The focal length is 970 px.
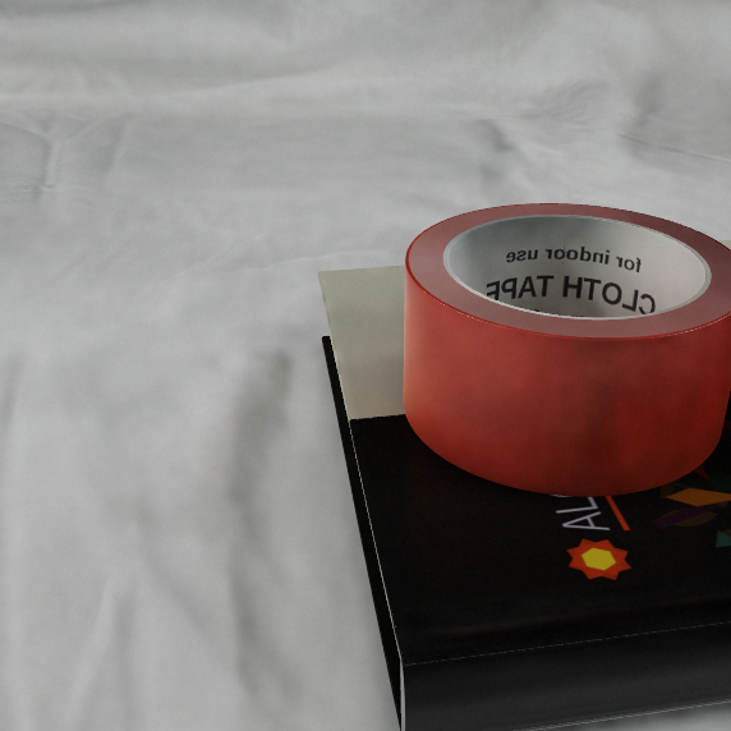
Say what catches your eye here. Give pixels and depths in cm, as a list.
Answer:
- red tape roll (615, 355): 23.9 cm

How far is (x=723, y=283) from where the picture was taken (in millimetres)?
266

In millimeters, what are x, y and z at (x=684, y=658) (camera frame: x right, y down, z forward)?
(74, 68, 219)

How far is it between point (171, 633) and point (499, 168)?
403 mm

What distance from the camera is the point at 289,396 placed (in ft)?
1.21

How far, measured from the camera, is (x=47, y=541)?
292 mm

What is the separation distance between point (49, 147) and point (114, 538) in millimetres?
449

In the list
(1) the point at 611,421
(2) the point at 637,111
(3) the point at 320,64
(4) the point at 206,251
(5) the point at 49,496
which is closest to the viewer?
(1) the point at 611,421

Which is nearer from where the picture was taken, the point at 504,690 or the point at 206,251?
the point at 504,690

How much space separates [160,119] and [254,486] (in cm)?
47.3

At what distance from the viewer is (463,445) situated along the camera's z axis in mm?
267

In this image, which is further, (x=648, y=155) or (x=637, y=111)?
(x=637, y=111)

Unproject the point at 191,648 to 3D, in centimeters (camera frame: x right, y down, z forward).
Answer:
(-4.5, 7.4, 25.1)

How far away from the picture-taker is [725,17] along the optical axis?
2.400 feet

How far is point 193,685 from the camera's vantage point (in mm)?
242

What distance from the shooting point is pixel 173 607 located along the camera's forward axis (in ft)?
0.86

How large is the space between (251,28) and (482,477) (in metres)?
0.60

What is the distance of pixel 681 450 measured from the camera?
261mm
